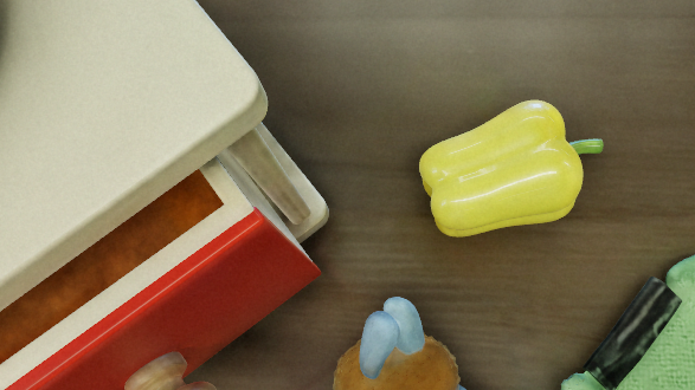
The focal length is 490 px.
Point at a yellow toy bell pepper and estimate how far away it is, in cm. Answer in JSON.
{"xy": [523, 182], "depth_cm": 17.5}
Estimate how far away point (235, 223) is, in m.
0.12
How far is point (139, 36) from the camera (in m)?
0.11
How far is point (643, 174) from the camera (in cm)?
21.7
